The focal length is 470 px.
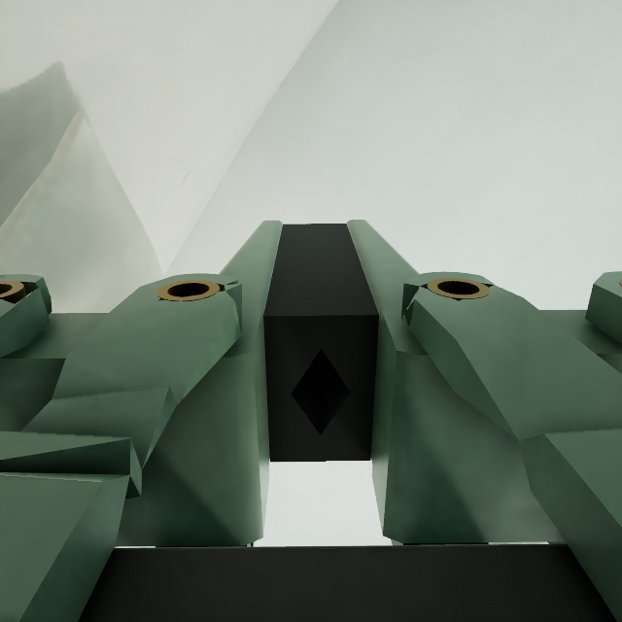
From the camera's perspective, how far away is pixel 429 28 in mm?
560

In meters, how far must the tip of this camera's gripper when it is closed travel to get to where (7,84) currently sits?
0.211

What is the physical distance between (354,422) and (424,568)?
38 mm

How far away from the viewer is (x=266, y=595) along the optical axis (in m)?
0.022

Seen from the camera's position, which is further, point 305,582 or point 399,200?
point 399,200

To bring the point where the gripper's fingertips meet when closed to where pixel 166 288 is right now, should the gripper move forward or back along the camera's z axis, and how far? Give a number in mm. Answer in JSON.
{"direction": "back", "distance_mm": 56}

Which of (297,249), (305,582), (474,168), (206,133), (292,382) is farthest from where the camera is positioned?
(474,168)

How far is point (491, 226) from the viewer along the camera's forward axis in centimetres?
64.8

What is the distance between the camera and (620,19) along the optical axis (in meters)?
0.505

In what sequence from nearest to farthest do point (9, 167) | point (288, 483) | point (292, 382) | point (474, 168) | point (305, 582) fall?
point (305, 582)
point (292, 382)
point (9, 167)
point (474, 168)
point (288, 483)

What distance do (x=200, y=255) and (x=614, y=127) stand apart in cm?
61.6

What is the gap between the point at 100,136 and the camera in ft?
1.066

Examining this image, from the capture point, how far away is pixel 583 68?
0.534m

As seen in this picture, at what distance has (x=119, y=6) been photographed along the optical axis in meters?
0.248

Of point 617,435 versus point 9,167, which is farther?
point 9,167

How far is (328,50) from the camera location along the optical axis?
60.3 centimetres

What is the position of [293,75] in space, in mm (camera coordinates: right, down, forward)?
(-23, -314, 630)

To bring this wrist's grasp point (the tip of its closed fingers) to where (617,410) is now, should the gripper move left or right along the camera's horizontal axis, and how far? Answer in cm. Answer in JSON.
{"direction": "right", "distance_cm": 1.8}

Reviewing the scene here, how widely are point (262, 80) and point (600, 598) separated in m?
0.581

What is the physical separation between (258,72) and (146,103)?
193mm

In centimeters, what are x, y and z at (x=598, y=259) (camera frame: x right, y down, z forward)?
(38.0, -6.8, 62.7)

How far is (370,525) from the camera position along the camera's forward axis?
102.3cm

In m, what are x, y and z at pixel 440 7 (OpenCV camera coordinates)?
(0.150, -0.351, 0.547)

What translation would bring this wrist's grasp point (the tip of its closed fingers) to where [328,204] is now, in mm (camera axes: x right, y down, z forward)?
(26, -150, 600)

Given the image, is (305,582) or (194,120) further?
(194,120)

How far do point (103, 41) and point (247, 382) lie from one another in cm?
28.3

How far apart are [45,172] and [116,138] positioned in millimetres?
138
